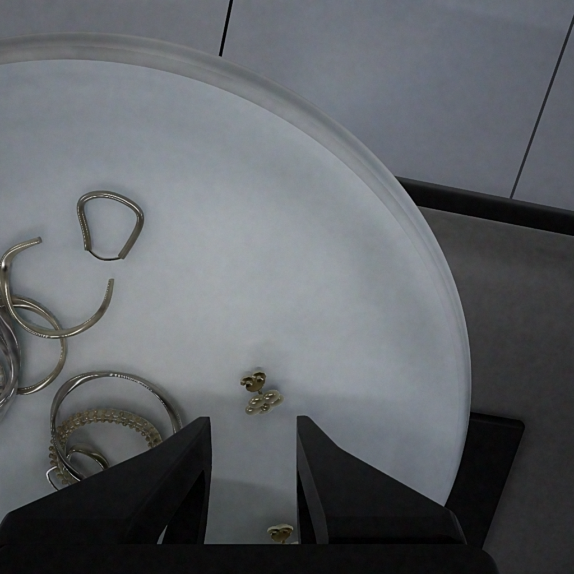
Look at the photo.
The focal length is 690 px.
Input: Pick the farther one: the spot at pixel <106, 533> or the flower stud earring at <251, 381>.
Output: The flower stud earring at <251, 381>.
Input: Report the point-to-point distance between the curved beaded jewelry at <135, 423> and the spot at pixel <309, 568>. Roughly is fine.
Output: 12 cm.
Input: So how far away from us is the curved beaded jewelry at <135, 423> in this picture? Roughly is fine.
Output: 21 cm.
